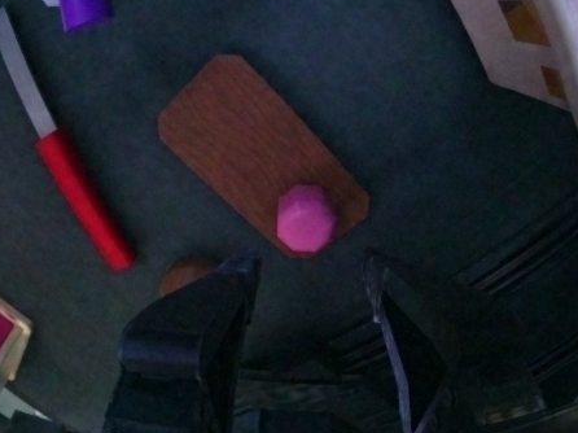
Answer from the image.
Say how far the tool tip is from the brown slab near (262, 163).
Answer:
0.051 m
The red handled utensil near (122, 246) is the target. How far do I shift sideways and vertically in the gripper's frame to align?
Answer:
Left: 0.103 m, down: 0.022 m
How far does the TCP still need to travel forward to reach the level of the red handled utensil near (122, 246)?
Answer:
0.033 m
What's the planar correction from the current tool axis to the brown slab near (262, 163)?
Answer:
Left: 0.021 m, up: 0.024 m
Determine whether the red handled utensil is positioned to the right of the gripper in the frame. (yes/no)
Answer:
No
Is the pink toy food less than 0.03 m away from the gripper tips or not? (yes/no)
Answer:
Yes
